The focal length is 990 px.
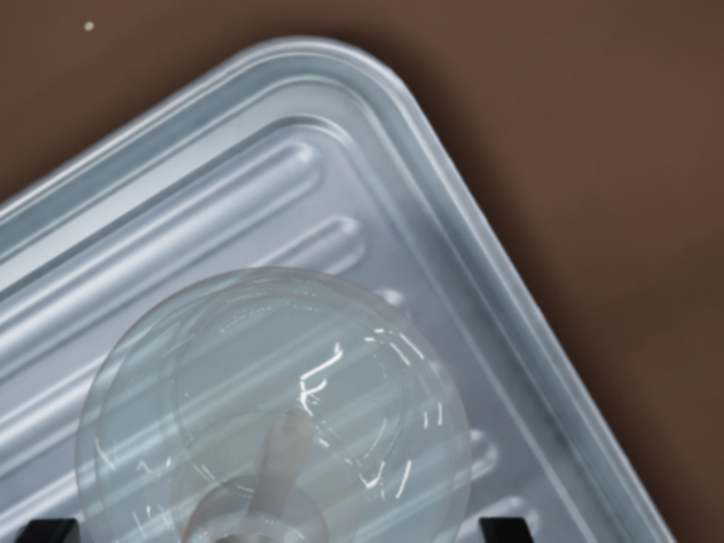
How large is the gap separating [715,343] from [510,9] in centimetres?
9.4

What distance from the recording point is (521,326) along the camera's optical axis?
22.5 centimetres

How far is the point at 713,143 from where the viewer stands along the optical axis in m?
0.230

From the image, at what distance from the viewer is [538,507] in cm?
24.4

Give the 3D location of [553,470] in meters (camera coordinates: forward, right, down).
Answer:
(0.244, 0.047, 0.049)

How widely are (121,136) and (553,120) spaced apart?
9.7cm

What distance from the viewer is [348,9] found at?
8.81 inches

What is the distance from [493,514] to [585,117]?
9.8 centimetres

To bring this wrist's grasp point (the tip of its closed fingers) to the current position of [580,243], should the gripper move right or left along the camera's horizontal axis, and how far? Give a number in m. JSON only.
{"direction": "right", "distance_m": 0.064}

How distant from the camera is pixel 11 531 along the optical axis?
0.244 metres

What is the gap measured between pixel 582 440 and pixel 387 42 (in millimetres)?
104

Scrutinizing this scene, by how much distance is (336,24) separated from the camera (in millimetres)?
224

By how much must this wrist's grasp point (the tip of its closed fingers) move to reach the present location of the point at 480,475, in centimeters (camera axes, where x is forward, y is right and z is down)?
(8.3, 4.1, 0.4)

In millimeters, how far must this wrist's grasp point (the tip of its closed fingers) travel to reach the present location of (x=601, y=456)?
97

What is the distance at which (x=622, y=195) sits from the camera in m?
0.232

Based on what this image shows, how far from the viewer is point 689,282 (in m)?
0.236

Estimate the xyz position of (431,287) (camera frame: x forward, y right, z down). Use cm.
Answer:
(23.4, 1.6, 0.4)

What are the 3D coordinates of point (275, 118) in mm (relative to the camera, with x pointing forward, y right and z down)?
(227, -20, -35)

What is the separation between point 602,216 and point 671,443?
6.0 cm

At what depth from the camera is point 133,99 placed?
8.96 inches

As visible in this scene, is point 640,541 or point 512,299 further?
point 640,541

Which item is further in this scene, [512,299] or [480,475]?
[480,475]

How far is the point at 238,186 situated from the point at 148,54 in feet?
0.118
